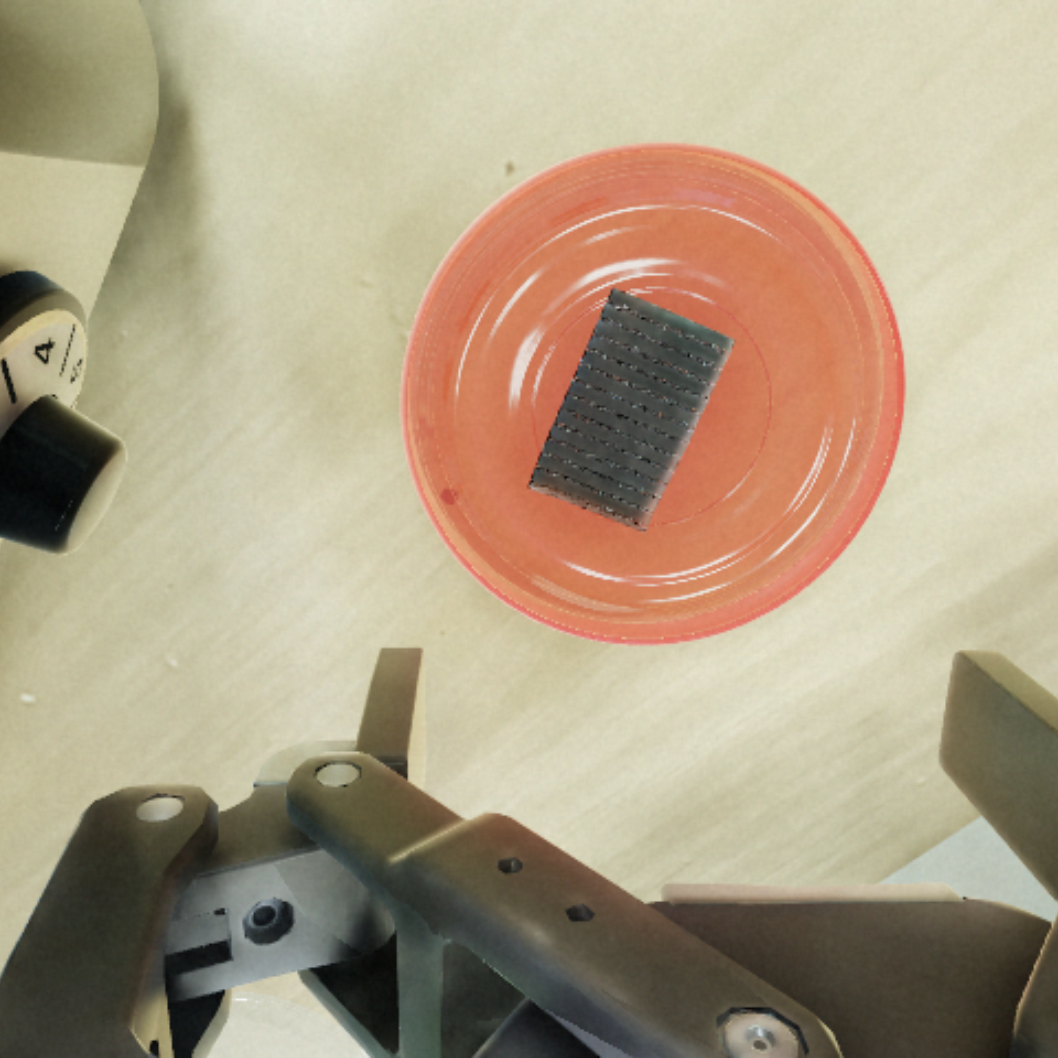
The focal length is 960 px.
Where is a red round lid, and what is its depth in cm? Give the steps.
Position in the image: (715, 448)
Opposite edges: (401, 393), (905, 393)
Apparent span = 905 − 401 = 504 px
Real span ≈ 9.0 cm
Depth = focal length × real span ÷ apparent span = 960 × 9.0 ÷ 504 = 17.1 cm
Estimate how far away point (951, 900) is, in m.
0.096
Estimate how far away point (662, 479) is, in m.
0.180
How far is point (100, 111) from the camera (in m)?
0.135
